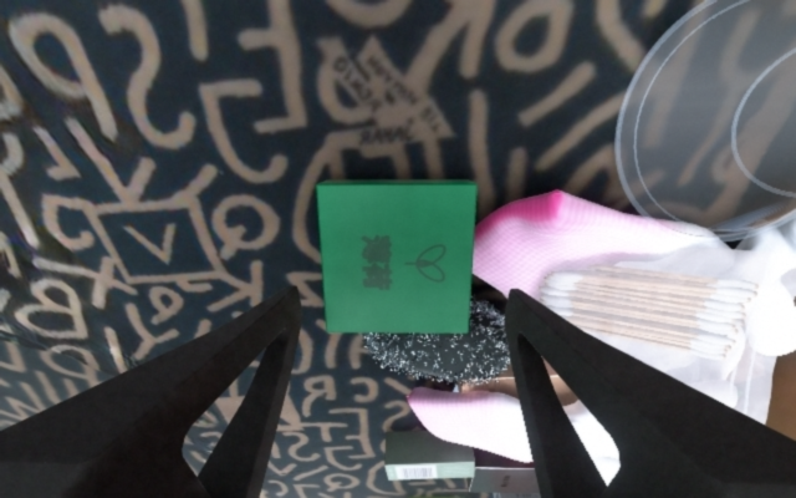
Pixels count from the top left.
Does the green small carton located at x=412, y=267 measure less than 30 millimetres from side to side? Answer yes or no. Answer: No.
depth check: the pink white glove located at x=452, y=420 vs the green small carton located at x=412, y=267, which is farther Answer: pink white glove
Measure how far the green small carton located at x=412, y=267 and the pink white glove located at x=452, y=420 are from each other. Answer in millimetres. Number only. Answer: 105
